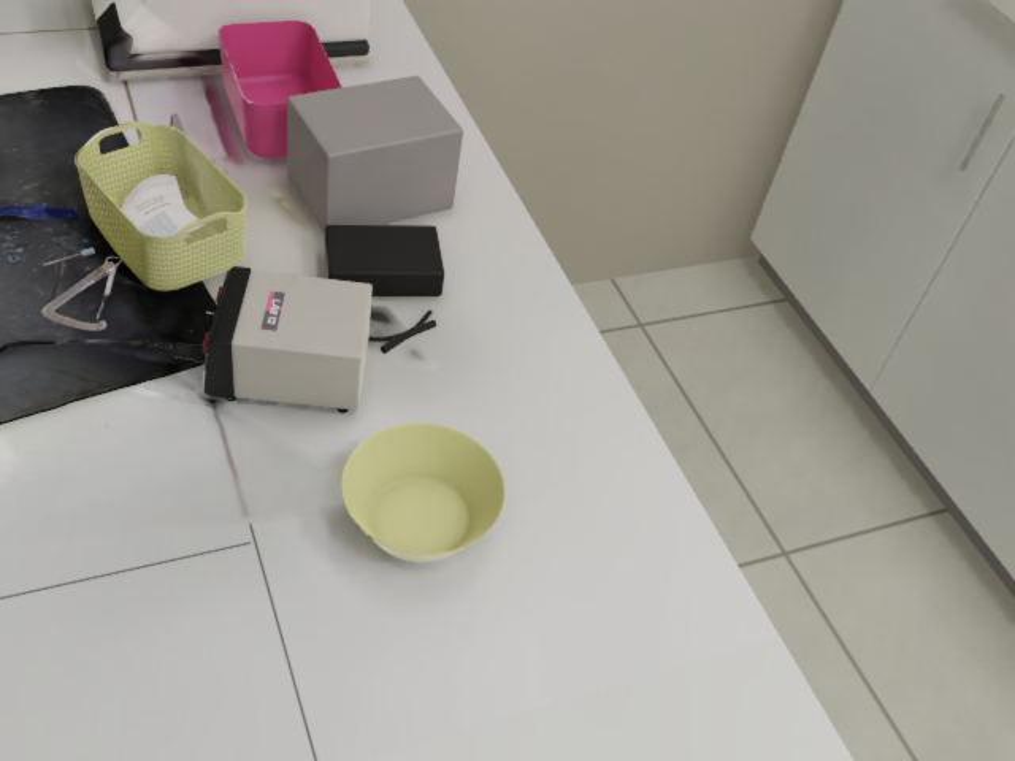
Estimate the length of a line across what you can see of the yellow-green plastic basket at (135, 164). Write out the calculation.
Physical size ≈ 13.5 cm
Edges: (115, 250), (209, 157)
Size in pixels = sqrt((209 - 115)^2 + (250 - 157)^2) = 132 px
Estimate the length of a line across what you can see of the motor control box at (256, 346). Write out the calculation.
Physical size ≈ 12.2 cm
Edges: (250, 399), (267, 271)
Size in pixels = sqrt((267 - 250)^2 + (399 - 271)^2) = 129 px
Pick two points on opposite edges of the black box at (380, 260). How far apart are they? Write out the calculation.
Physical size ≈ 12.1 cm
Edges: (325, 260), (442, 260)
Size in pixels = 442 - 325 = 117 px
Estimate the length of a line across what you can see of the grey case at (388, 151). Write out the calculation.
Physical size ≈ 20.4 cm
Edges: (287, 168), (462, 139)
Size in pixels = sqrt((462 - 287)^2 + (168 - 139)^2) = 177 px
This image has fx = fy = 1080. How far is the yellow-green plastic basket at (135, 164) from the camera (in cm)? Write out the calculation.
Distance from the camera = focal length * physical size / size in pixels = 1080 * 13.5 / 132 = 110.5 cm
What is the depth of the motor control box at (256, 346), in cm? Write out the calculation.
Distance from the camera = focal length * physical size / size in pixels = 1080 * 12.2 / 129 = 102.1 cm
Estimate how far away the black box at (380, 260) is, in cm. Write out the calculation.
Distance from the camera = focal length * physical size / size in pixels = 1080 * 12.1 / 117 = 111.7 cm
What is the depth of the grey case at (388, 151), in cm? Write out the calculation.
Distance from the camera = focal length * physical size / size in pixels = 1080 * 20.4 / 177 = 124.5 cm
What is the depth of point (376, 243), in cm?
113.9
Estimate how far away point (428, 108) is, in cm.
119.1
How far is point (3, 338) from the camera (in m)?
1.018
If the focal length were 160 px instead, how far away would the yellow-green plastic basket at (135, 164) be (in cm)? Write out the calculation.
Distance from the camera = focal length * physical size / size in pixels = 160 * 13.5 / 132 = 16.4 cm
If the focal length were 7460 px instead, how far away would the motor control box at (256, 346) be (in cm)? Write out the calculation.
Distance from the camera = focal length * physical size / size in pixels = 7460 * 12.2 / 129 = 705.5 cm
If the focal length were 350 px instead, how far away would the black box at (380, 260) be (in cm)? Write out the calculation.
Distance from the camera = focal length * physical size / size in pixels = 350 * 12.1 / 117 = 36.2 cm
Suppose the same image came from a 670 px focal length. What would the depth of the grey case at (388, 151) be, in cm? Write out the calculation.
Distance from the camera = focal length * physical size / size in pixels = 670 * 20.4 / 177 = 77.2 cm
